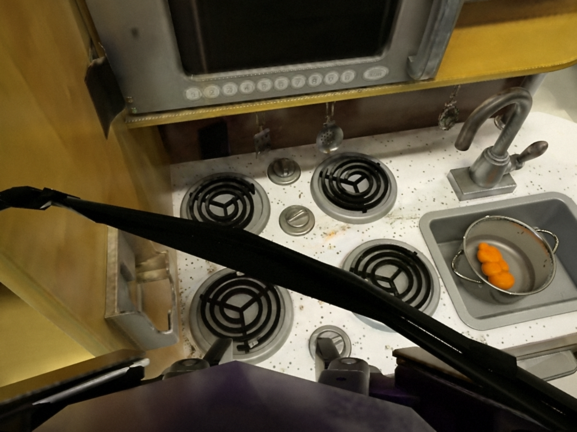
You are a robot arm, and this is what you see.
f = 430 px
[request] Could you check which is nearer to the camera, pixel [225, 328] or the stove knob at [281, 169]?
[reply] pixel [225, 328]
[request] Range to the tap spout at [488, 110]?
[reply] 0.516 m
[request] How long would a straight line from the tap lever at [537, 146] to pixel [568, 195] be?
[reply] 0.136 m
[request] Give me the range from the camera to the tap lever at [537, 146].
[reply] 0.600 m
[request] How much distance separates the camera from pixel [105, 227]?
[reply] 0.292 m
